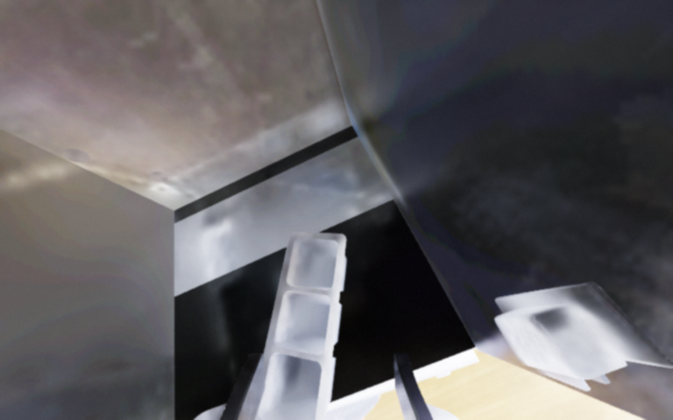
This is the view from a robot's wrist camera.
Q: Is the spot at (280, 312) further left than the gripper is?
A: yep
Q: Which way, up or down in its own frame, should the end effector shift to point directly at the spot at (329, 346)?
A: In the end effector's frame, the vertical direction toward the spot at (329, 346) is down.
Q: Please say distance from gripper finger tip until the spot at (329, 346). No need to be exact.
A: The gap from the gripper tips to the spot at (329, 346) is around 4 centimeters.
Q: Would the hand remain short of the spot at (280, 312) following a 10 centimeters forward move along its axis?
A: nope
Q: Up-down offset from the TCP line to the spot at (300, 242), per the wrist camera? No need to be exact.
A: The up/down offset of the spot at (300, 242) from the tool axis, in the gripper's frame, is 4 centimeters up.
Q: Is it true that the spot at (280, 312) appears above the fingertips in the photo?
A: Yep.
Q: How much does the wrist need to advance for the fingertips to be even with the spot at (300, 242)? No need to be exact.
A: Depth-wise, along the approach, the spot at (300, 242) lies in front of the fingers by 9 centimeters.
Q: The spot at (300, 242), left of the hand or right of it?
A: To line up with the spot at (300, 242), the gripper must shift left.
